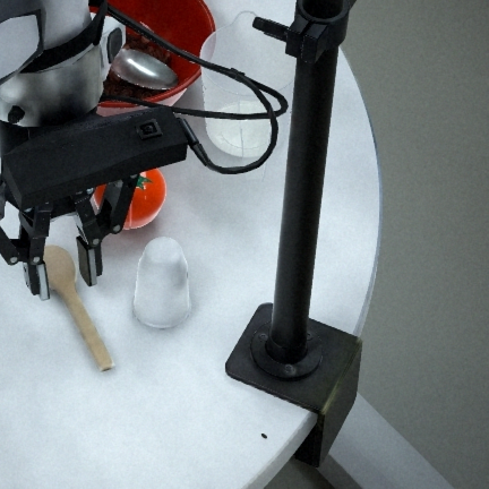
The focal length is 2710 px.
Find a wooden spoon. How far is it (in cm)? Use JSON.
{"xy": [58, 274], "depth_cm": 213.7}
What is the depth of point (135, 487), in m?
2.01
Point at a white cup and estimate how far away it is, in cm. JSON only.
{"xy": [154, 302], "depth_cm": 208.4}
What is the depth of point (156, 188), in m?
2.14
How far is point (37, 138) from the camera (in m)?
1.95
